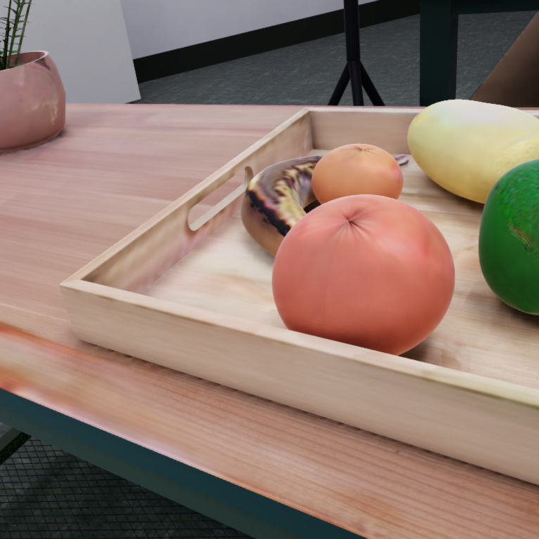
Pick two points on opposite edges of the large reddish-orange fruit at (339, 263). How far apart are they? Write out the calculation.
Real size: about 7.3 cm
Opposite edges: (278, 249), (453, 291)
Apparent size = sqrt((453 - 278)^2 + (291 - 249)^2) = 180 px
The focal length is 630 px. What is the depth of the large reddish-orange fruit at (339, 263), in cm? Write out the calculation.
Depth = focal length * real size / apparent size = 630 * 7.3 / 180 = 25.6 cm
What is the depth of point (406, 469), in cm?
23.4
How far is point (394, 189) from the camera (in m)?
0.382
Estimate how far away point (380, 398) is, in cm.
23.9
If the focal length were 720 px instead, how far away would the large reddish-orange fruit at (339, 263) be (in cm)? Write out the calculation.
Depth = focal length * real size / apparent size = 720 * 7.3 / 180 = 29.2 cm
